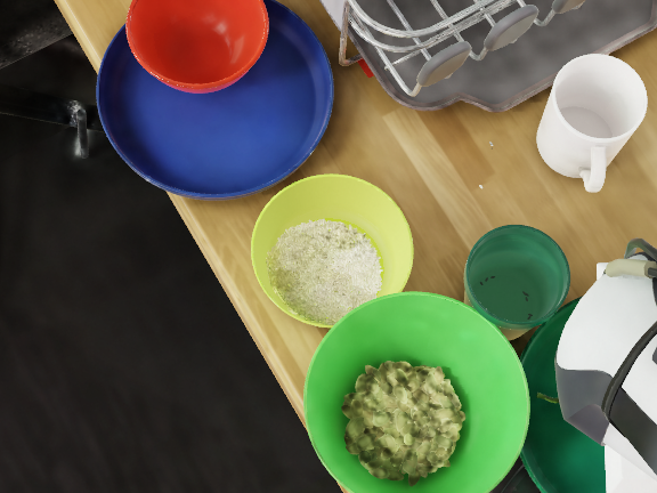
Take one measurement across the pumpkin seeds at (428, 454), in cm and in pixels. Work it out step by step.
Real span ≈ 2.9 cm
Endpoints: (417, 433), (436, 469)
Span in the image = √((436 - 417)² + (469 - 433)²) = 41 px
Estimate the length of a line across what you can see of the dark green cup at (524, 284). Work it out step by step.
Real span ≈ 7.5 cm
Endpoints: (475, 243), (556, 311)
Span in the image = √((556 - 475)² + (311 - 243)²) = 106 px
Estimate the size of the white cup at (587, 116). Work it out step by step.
Real span ≈ 10.3 cm
Endpoints: (555, 170), (622, 60)
Span in the image = √((622 - 555)² + (170 - 60)²) = 129 px
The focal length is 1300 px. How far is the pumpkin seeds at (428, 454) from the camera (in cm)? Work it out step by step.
Depth = focal length × real span / span in the image = 1300 × 2.9 / 41 = 92.0 cm
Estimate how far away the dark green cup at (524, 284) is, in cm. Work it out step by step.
Depth = focal length × real span / span in the image = 1300 × 7.5 / 106 = 92.0 cm
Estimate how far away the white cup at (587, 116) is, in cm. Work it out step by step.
Depth = focal length × real span / span in the image = 1300 × 10.3 / 129 = 103.8 cm
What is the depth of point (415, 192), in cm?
102.5
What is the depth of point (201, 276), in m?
1.782
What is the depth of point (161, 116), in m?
1.030
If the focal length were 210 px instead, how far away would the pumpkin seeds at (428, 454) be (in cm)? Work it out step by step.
Depth = focal length × real span / span in the image = 210 × 2.9 / 41 = 14.9 cm
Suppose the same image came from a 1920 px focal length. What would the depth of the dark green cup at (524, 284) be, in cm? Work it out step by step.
Depth = focal length × real span / span in the image = 1920 × 7.5 / 106 = 135.8 cm
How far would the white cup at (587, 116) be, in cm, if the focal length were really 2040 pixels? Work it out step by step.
Depth = focal length × real span / span in the image = 2040 × 10.3 / 129 = 162.9 cm
